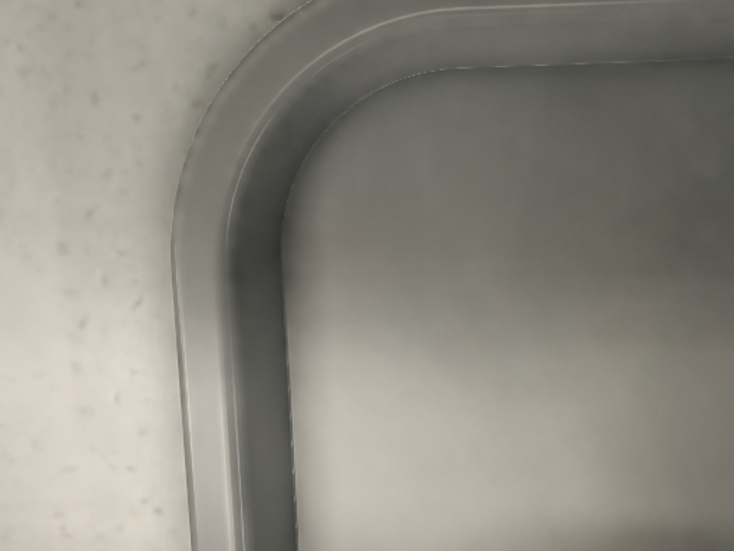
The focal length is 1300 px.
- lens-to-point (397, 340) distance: 26.9 centimeters
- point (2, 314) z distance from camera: 27.4 centimeters
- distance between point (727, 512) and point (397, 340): 8.0 centimeters
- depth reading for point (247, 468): 26.1 centimeters
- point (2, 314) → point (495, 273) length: 10.3 centimeters
